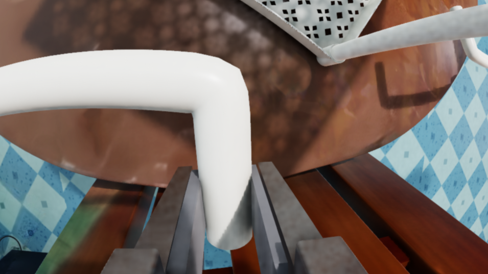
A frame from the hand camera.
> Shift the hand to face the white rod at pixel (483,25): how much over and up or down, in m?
0.115 m to the right; 0.068 m up
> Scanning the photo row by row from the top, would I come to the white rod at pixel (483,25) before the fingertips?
yes
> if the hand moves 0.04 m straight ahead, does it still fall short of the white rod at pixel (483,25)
no
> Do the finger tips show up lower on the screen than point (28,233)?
no
